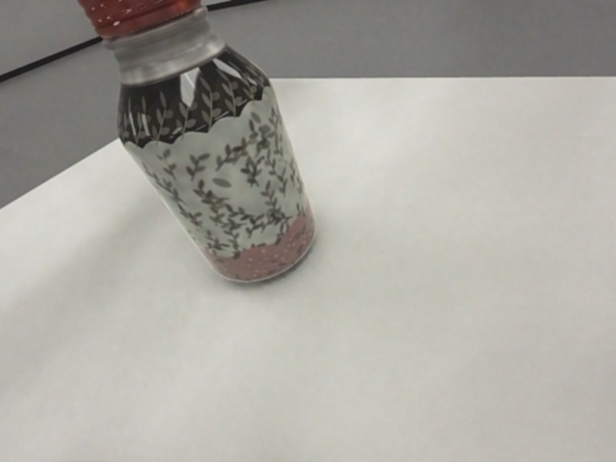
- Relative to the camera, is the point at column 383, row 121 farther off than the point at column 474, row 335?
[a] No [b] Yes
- b
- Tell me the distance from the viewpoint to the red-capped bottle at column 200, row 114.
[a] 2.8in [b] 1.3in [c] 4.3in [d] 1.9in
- c
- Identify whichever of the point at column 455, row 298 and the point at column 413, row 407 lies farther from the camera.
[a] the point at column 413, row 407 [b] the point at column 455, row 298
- b
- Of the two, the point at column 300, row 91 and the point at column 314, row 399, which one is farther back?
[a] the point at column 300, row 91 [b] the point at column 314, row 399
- a
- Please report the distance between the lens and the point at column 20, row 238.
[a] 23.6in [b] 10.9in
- b
